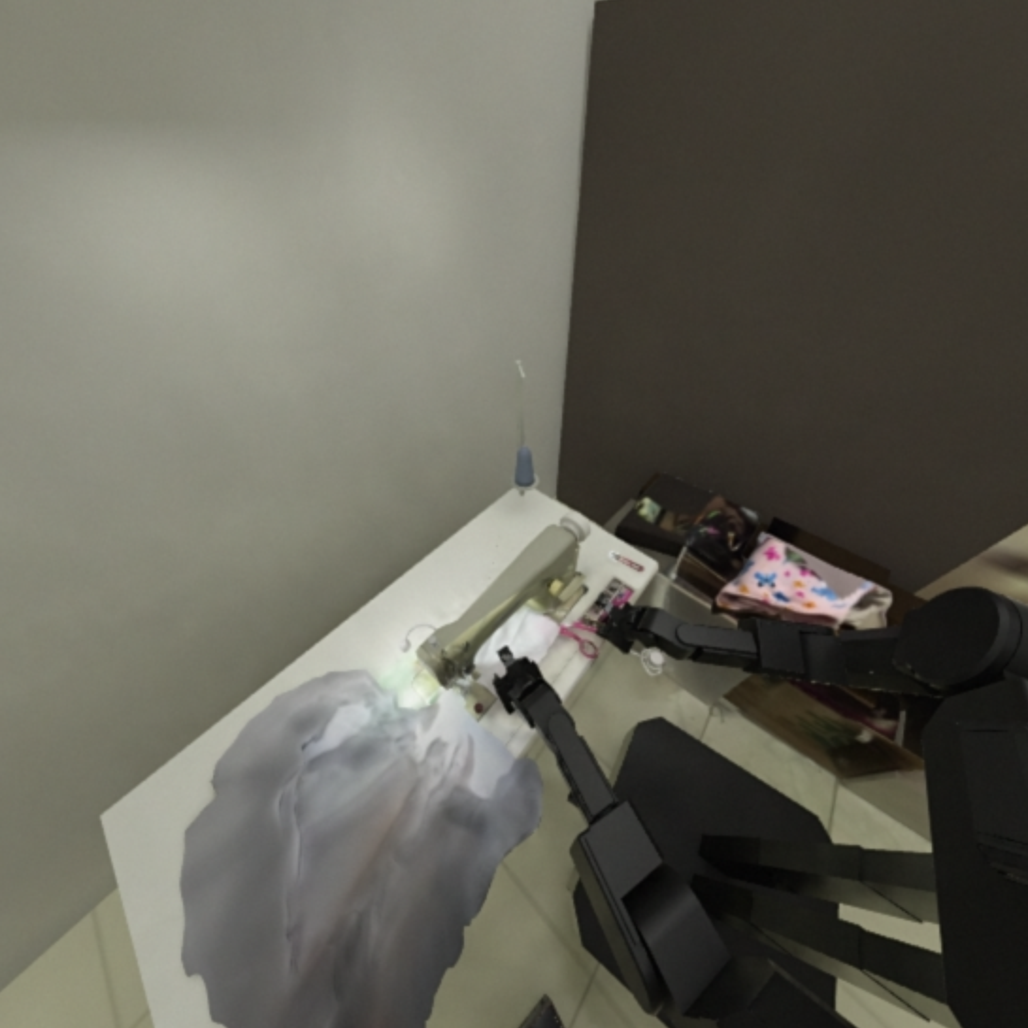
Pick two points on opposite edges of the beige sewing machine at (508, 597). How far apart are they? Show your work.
True size ≈ 50.7 cm
Edge pixels: (424, 699), (564, 530)
Size in the image = √((564 - 424)² + (699 - 530)²) = 219 px
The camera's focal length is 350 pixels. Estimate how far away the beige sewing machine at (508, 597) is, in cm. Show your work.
Distance = focal length · true size / size in the image = 350 · 50.7 / 219 = 81.0 cm
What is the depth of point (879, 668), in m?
0.49
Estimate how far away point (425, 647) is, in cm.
65.9
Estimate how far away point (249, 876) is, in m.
0.58
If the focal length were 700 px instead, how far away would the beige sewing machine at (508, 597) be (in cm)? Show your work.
Distance = focal length · true size / size in the image = 700 · 50.7 / 219 = 162.1 cm
